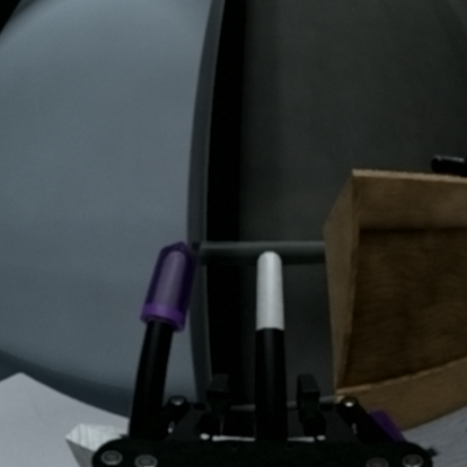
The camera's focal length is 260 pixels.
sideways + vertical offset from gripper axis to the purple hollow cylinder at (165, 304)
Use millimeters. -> Left: 58 millimeters, up: 36 millimeters
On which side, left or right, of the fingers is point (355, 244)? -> Right
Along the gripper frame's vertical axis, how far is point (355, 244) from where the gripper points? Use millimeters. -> Up: 72 millimeters
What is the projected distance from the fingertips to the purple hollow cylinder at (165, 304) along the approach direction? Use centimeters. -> 3.1 centimeters
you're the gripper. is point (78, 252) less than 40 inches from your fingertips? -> Yes
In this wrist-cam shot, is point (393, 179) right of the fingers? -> Yes
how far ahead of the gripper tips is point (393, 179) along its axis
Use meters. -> 0.045 meters
